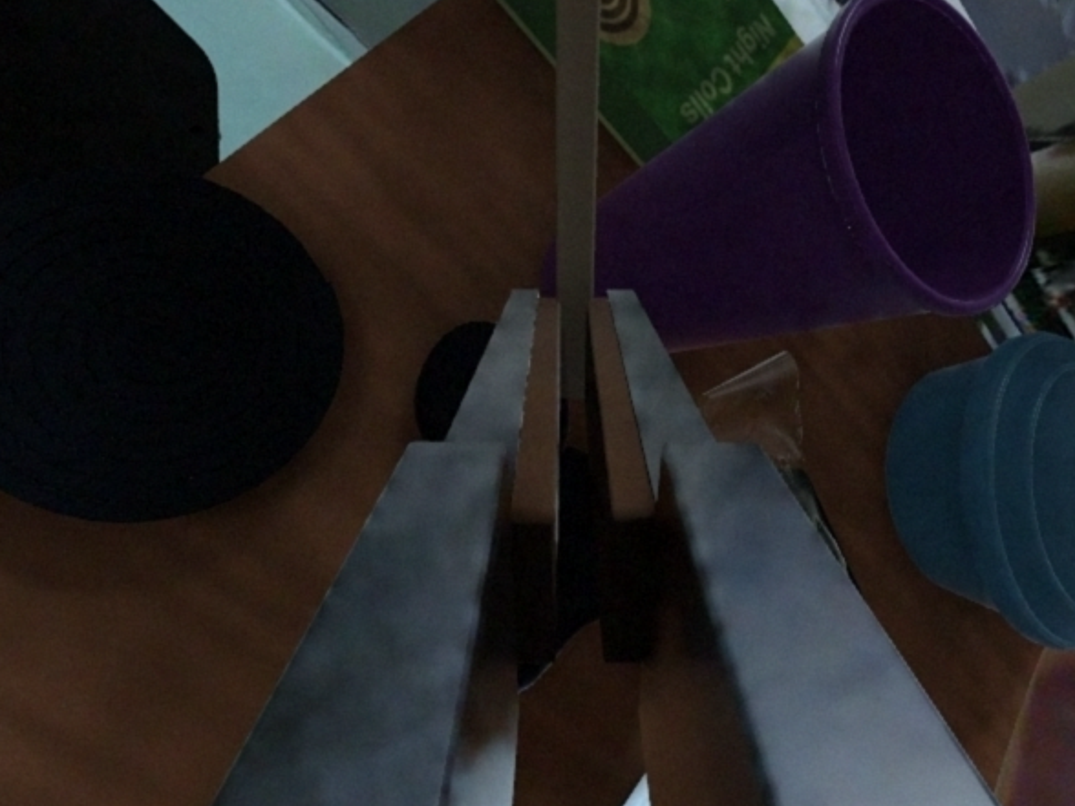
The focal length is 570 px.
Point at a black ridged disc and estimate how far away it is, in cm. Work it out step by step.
Position in the image: (147, 404)
Edges: (121, 166), (121, 522)
Size in the image = 522 - 166 = 356 px
Actual size ≈ 11.7 cm
Distance = focal length × actual size / size in the image = 570 × 11.7 / 356 = 18.7 cm
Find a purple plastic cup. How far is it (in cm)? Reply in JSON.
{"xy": [898, 147], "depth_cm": 19.5}
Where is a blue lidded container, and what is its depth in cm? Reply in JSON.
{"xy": [1043, 536], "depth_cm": 31.1}
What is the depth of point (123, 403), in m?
0.182
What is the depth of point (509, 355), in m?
0.059
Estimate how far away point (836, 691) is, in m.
0.020
